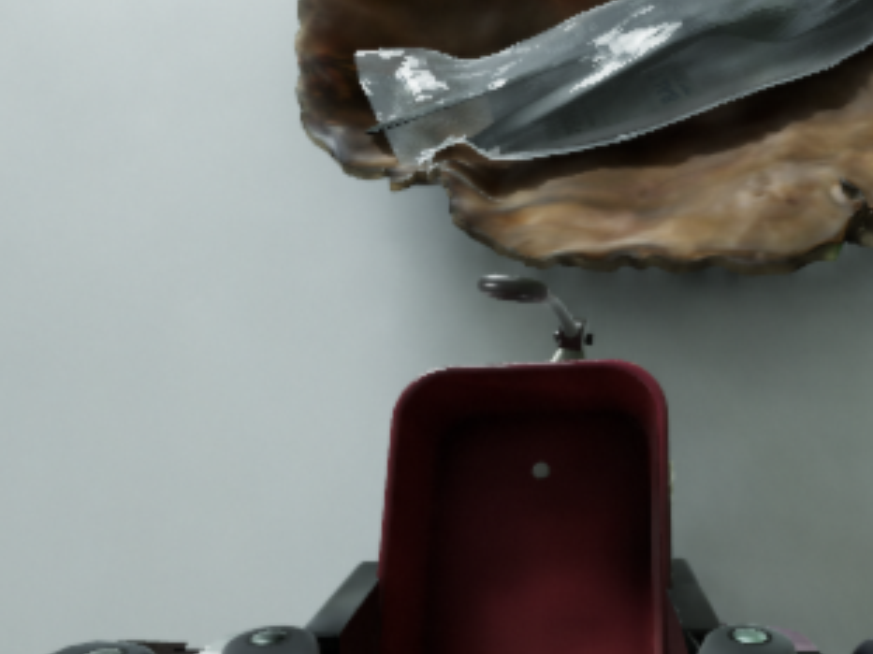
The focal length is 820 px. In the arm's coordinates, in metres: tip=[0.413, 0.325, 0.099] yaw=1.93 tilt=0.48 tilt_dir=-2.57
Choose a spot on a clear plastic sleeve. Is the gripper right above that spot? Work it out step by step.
Clear plastic sleeve: at (683, 29)
Spot straight below the gripper: (559, 634)
Gap right in the picture ≈ 0.040 m
Gap up in the picture ≈ 0.183 m
Picture right, in the arm's axes = (cos(yaw), sin(yaw)) = (cos(1.93), sin(1.93)) = (-0.352, 0.936)
Picture up, in the arm's axes = (-sin(yaw), cos(yaw)) = (-0.936, -0.352)
Move = gap right × picture right + gap up × picture up = 0.040 × (-0.352, 0.936) + 0.183 × (-0.936, -0.352) = (-0.185, -0.027) m
New position = tip + move = (0.413, 0.325) + (-0.185, -0.027) = (0.228, 0.298) m
Length of the move = √((-0.185)² + (-0.027)²) = 0.187 m
Lined up (within 0.02 m)? 0.187 ≥ 0.02, so no
